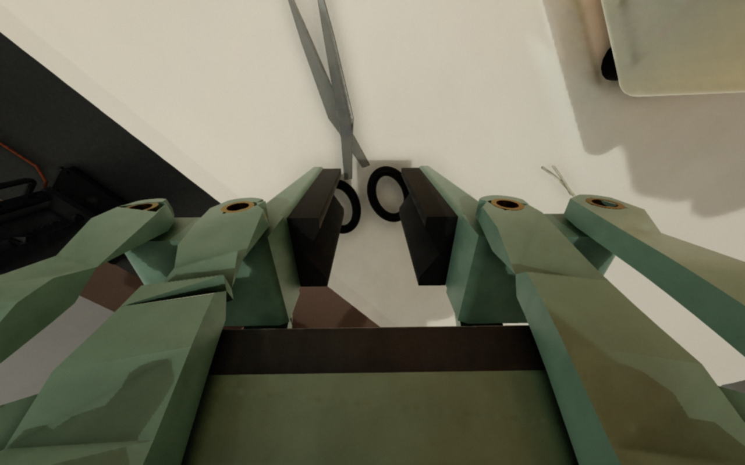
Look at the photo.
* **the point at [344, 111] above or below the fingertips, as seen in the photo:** Above.
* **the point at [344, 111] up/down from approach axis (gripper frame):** 3.2 cm up.
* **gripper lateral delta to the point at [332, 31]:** 1.5 cm left.
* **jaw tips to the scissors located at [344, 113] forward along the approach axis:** 2.2 cm.
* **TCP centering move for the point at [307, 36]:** 2.6 cm left, then 5.9 cm up.
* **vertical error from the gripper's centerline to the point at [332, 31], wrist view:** 6.0 cm up.
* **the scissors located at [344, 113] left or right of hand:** Left.
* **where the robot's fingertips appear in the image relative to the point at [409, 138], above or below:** Below.
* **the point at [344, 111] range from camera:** 10.7 cm.
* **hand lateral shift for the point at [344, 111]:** 1.2 cm left.
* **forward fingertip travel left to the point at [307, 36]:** 2.4 cm.
